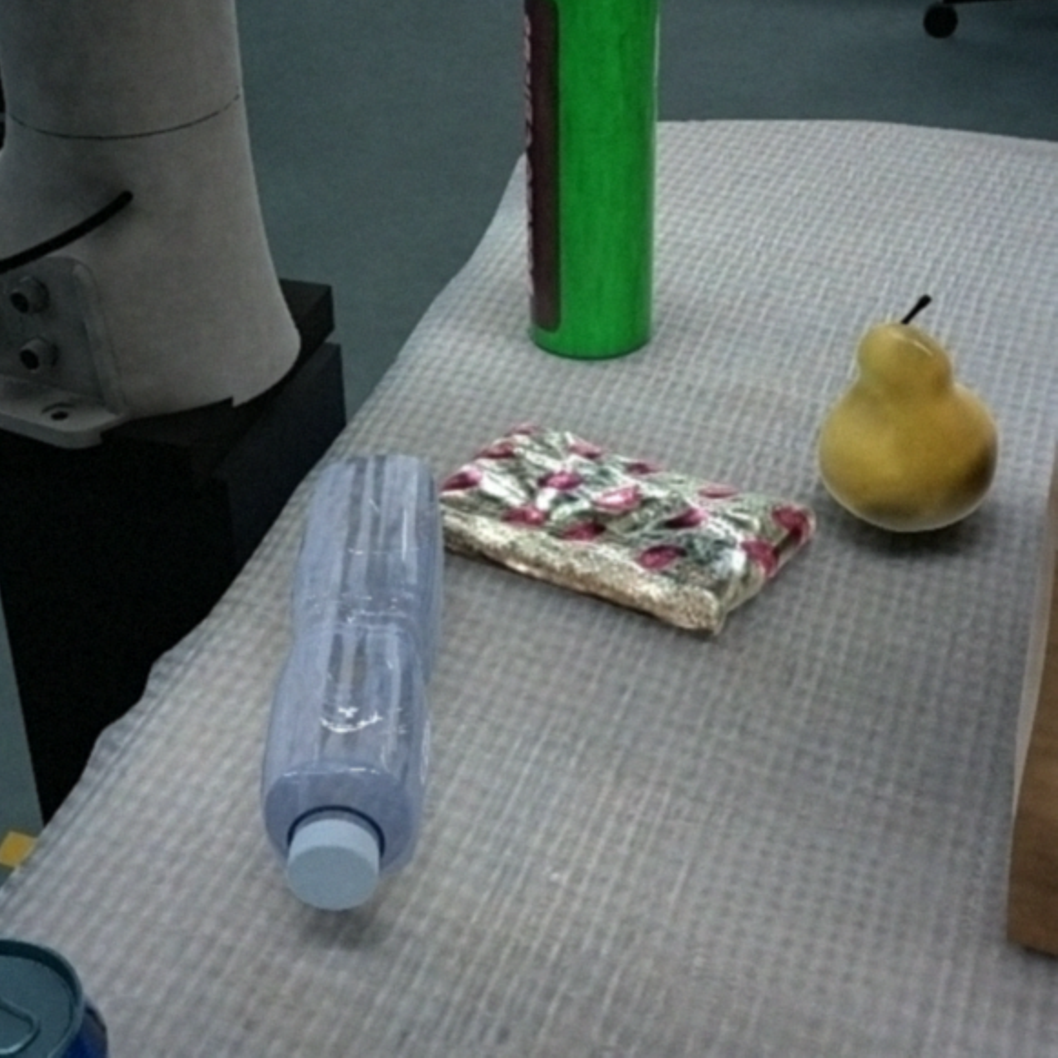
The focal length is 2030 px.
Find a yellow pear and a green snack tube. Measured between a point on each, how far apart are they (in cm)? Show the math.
Yellow pear: at (907, 408), depth ≈ 86.5 cm
Green snack tube: at (592, 303), depth ≈ 102.9 cm
Difference across the image ≈ 13.8 cm
Depth difference = 102.9 − 86.5 = 16.4 cm
Straight-line distance = √(difference across the image² + depth difference²) = √(13.8² + 16.4²) = 21.4 cm
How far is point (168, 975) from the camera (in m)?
0.69
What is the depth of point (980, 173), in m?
1.23
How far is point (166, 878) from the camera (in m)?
0.73
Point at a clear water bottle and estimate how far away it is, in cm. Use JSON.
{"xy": [374, 769], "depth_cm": 69.7}
